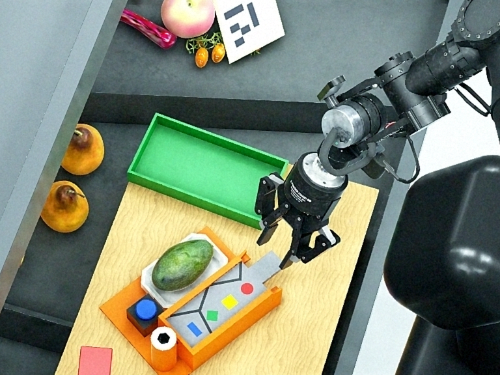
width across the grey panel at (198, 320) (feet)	0.2
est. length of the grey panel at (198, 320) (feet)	0.6
